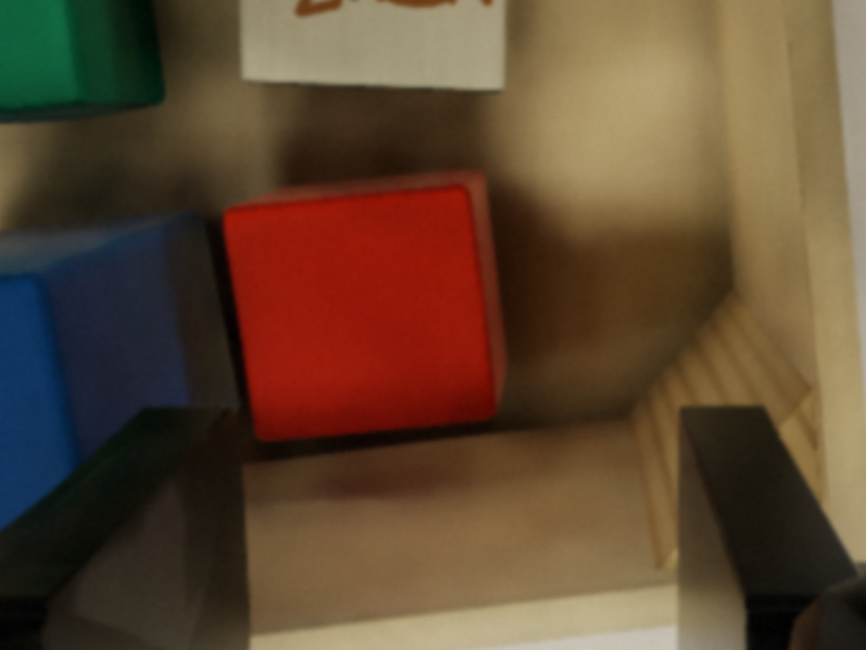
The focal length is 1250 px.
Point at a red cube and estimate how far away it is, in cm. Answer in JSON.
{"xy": [364, 328], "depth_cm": 15.0}
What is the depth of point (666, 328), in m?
0.180
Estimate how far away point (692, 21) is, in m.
0.172
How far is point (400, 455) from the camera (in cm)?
17.7
